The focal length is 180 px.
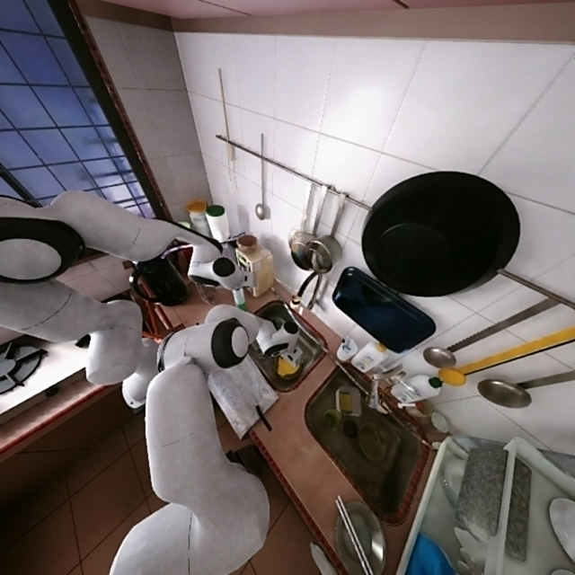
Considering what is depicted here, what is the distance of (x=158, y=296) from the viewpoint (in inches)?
36.54

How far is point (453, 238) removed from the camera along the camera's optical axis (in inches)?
14.47

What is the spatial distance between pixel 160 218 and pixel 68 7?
32.59 inches

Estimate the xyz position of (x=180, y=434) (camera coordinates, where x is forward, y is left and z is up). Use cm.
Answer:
(29.8, 17.7, -24.2)

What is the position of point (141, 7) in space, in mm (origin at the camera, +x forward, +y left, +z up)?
(591, 475, 911)

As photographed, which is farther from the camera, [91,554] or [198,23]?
[91,554]

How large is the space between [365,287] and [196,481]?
2.051 ft

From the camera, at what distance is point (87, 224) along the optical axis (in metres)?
0.34

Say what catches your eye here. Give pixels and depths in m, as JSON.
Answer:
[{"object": "dark blue tray", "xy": [381, 322], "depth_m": 0.657}, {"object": "metal kitchen utensil", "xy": [321, 247], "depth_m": 0.645}, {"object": "rectangular container", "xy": [354, 390], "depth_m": 0.899}, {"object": "steel dish", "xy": [365, 523], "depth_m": 0.575}]

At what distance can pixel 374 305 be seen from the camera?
0.64 metres

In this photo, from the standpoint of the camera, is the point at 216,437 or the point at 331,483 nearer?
the point at 216,437

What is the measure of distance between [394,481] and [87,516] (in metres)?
1.64

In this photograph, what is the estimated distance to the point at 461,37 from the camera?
29.7 cm

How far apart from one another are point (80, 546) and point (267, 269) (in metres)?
1.73

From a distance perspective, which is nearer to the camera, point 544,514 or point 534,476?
point 544,514

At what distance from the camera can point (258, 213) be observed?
885 millimetres

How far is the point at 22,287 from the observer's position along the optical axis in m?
0.32

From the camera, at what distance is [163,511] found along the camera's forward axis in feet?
1.08
